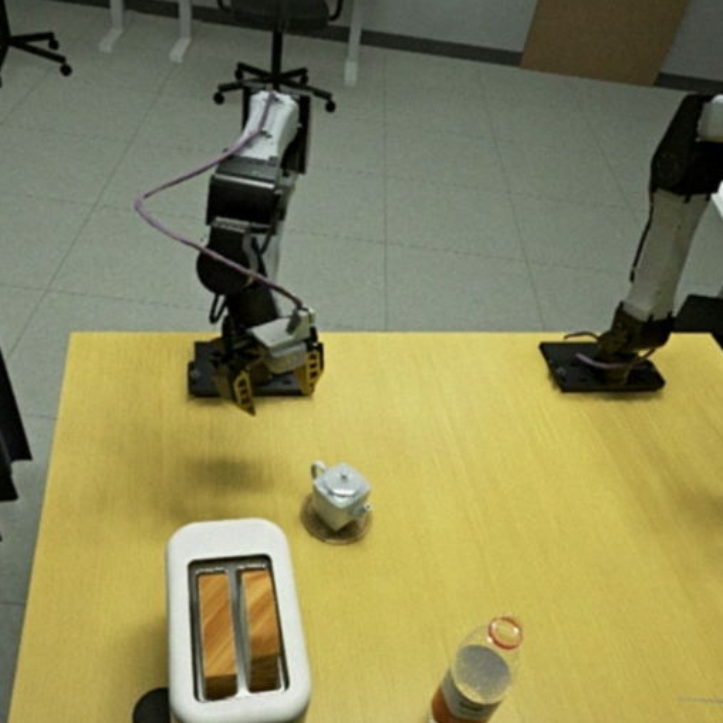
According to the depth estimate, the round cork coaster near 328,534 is 0.934 m from the camera.
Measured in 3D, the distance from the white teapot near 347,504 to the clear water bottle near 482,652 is 0.303 m.
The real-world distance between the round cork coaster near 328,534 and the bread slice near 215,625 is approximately 0.333 m.
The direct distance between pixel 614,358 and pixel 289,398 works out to 0.547 m.
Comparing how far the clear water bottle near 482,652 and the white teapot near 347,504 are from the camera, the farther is the white teapot.
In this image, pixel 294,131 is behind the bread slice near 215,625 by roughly 0.364 m.
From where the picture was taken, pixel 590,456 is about 1.127 m away.
